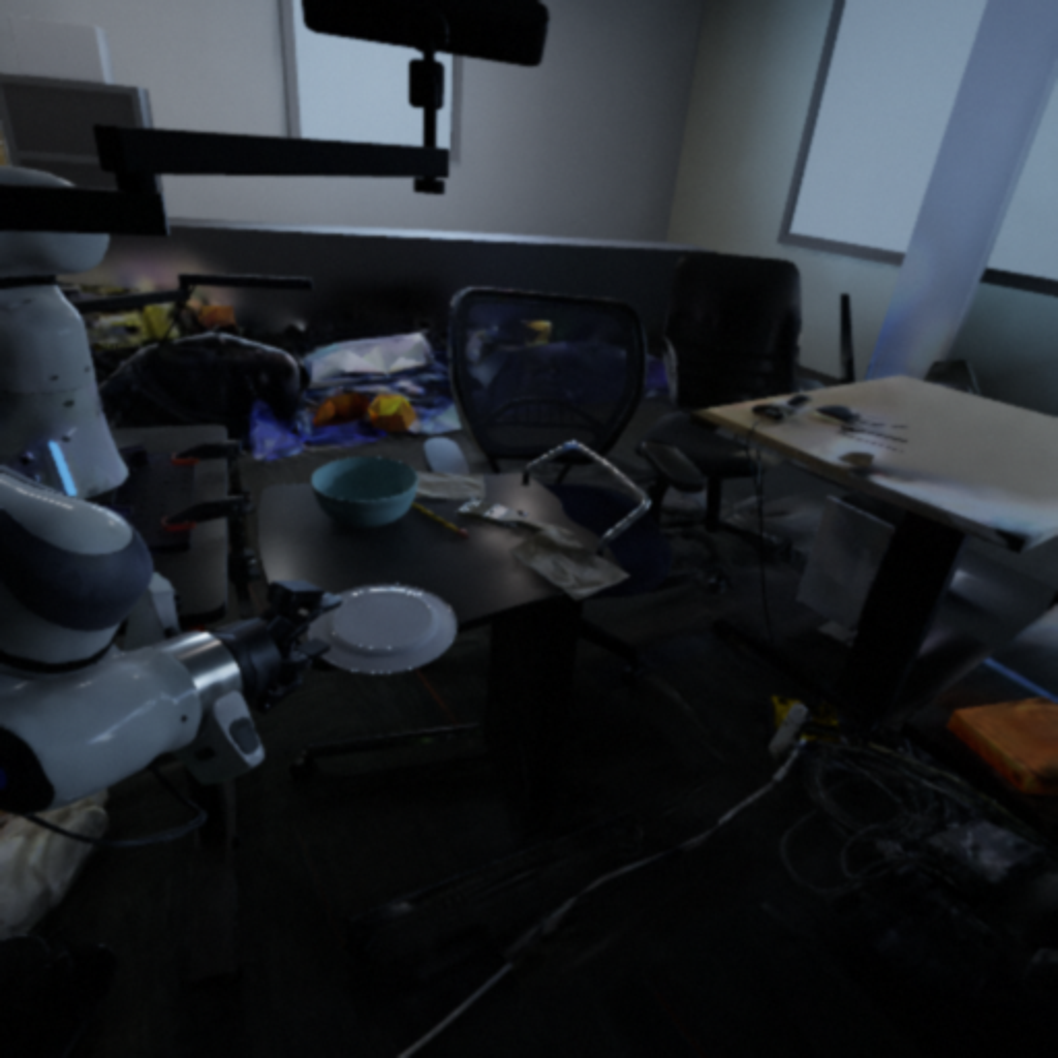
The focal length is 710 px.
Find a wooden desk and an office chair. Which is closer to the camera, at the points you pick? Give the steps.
Wooden desk: pixel (957, 490), depth ≈ 137.4 cm
Office chair: pixel (532, 368), depth ≈ 187.1 cm
Compare the depths: 137.4 < 187.1
Answer: wooden desk
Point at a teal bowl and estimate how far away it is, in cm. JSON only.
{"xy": [368, 482], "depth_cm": 123.1}
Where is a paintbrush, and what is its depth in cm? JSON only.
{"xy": [494, 515], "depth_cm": 118.7}
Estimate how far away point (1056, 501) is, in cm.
136.8
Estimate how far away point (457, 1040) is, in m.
1.131
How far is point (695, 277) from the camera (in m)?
2.353
